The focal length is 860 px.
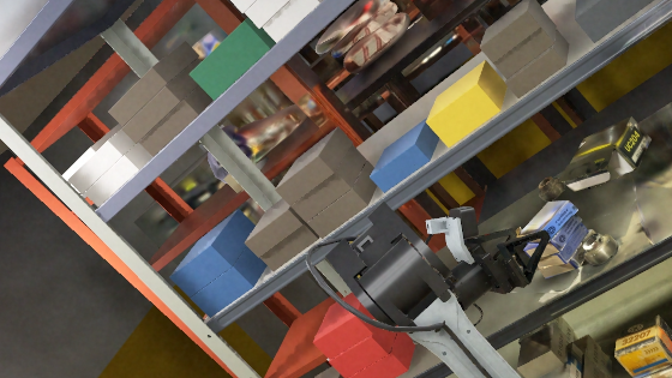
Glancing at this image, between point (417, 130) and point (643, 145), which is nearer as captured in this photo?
point (417, 130)

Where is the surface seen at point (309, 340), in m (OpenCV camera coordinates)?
(-0.090, 0.505, 2.858)

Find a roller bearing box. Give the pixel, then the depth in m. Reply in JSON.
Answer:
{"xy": [571, 246], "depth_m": 1.243}

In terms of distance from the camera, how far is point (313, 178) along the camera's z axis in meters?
1.252

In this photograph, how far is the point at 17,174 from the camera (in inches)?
103.95

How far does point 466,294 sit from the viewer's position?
1.195 meters

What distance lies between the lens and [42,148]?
2685 mm

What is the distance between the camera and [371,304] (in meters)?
0.874

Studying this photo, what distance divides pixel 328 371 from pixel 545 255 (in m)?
0.488

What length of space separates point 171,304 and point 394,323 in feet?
2.080

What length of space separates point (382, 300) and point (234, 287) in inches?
22.40

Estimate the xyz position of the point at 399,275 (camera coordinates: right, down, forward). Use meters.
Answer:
(0.064, 0.088, 0.874)

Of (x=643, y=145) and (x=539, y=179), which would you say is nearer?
(x=643, y=145)

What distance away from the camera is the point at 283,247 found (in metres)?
1.343

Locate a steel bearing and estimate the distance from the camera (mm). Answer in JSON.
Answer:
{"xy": [599, 249], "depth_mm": 1196}

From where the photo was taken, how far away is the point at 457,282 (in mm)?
1197

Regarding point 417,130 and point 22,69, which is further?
point 22,69

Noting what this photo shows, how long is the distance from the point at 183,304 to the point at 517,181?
1.366 metres

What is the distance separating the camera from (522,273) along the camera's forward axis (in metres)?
1.170
